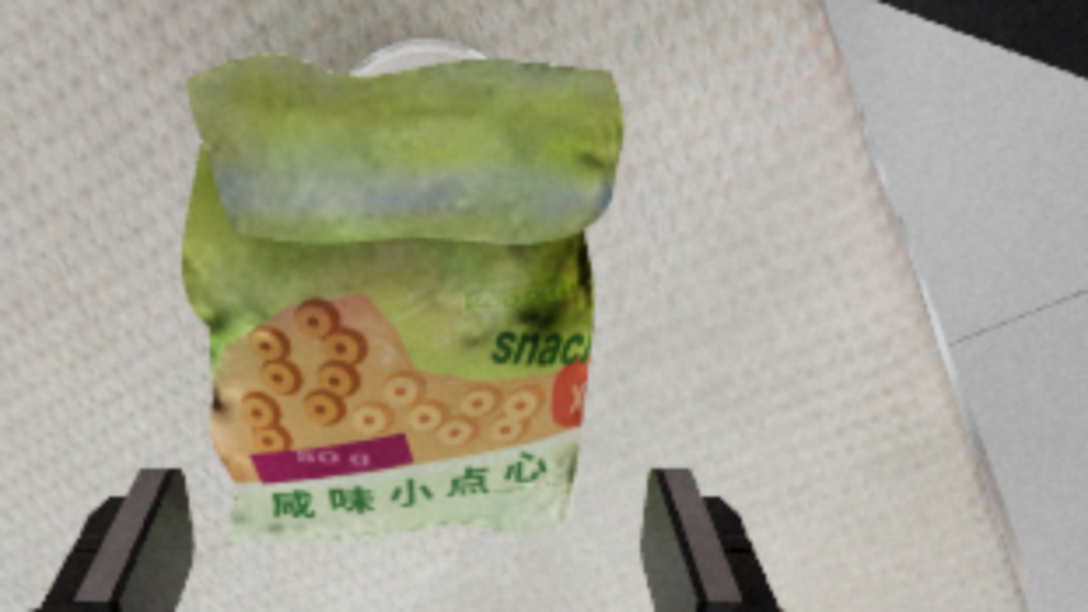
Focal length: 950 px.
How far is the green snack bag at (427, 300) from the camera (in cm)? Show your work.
Physical size ≈ 8.9 cm
Edges: (185, 295), (594, 304)
Apparent size = √((594 − 185)² + (304 − 295)²) = 409 px
Depth = focal length × physical size / apparent size = 950 × 8.9 / 409 = 20.7 cm
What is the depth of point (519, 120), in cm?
18.4
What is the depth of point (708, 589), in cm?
14.2
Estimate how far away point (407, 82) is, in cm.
18.0
